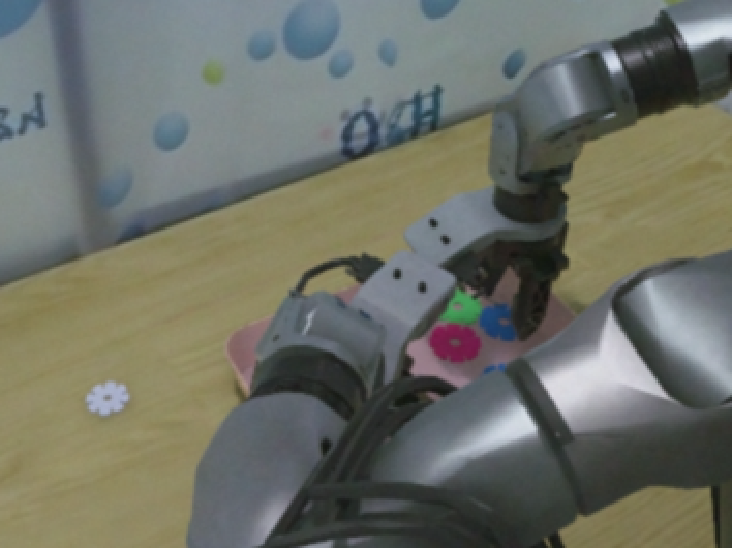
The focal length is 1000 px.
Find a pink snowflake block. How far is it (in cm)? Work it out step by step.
Pixel: (441, 338)
Edge pixels: (430, 342), (481, 342)
Size in the image = 481 - 430 = 51 px
Physical size ≈ 4.1 cm
Depth = focal length * physical size / size in the image = 1000 * 4.1 / 51 = 80.4 cm
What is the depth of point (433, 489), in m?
0.358
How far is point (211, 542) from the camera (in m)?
0.387
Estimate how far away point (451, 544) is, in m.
0.351
